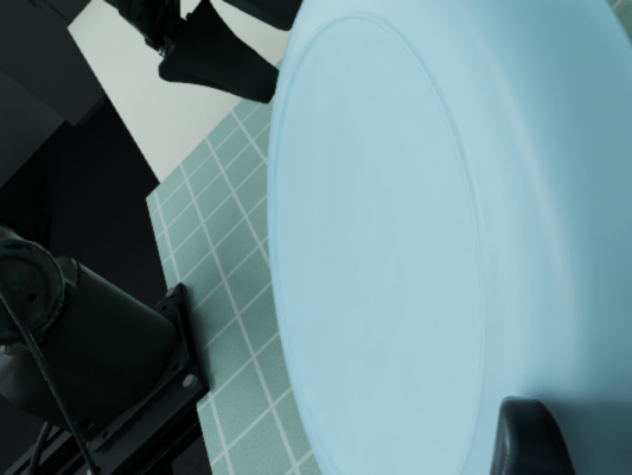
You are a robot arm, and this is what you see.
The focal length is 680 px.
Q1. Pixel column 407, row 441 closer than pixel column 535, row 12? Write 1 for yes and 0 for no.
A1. 0

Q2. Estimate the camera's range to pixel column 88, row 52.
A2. The distance between the lens and pixel column 88, row 52 is 133.8 cm.

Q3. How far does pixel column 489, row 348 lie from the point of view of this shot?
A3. The estimated depth of pixel column 489, row 348 from the camera is 12.3 cm.

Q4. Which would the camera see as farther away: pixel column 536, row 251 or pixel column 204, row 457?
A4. In this photo, of pixel column 536, row 251 and pixel column 204, row 457, the more distant one is pixel column 204, row 457.

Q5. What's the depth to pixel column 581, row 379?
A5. In this image, the depth of pixel column 581, row 379 is roughly 10.8 cm.

